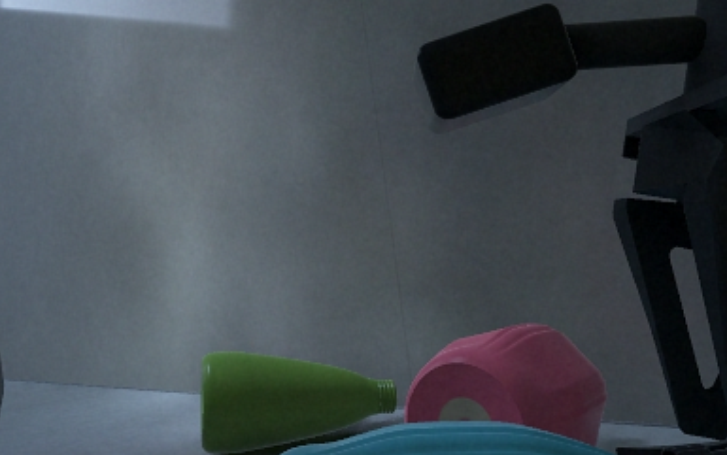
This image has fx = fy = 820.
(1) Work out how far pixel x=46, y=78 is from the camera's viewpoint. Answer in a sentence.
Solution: The camera is separated from pixel x=46, y=78 by 105 cm.
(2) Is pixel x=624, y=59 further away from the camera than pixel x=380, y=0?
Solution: no
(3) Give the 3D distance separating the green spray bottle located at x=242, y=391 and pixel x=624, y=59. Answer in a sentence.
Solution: The distance separating the green spray bottle located at x=242, y=391 and pixel x=624, y=59 is roughly 40 cm.
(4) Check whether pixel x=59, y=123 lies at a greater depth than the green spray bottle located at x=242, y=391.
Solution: yes
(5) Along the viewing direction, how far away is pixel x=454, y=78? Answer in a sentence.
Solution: Seen from the camera, pixel x=454, y=78 lies at a depth of 23 cm.
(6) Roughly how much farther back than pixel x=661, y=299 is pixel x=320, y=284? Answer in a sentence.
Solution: Compared with pixel x=661, y=299, pixel x=320, y=284 is farther from the lens by 45 cm.
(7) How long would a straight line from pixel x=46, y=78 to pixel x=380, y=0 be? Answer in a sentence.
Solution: The direct distance between pixel x=46, y=78 and pixel x=380, y=0 works out to 59 cm.
